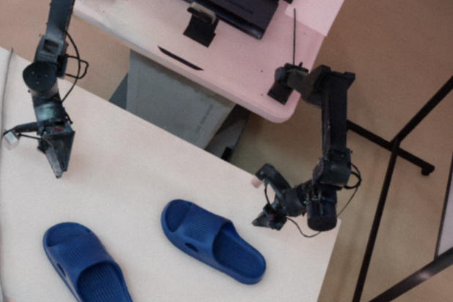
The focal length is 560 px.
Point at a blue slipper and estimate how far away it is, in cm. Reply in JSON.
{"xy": [73, 243], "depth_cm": 116.2}
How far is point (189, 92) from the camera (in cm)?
182.4
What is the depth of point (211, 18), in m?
1.518
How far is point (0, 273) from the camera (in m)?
1.138
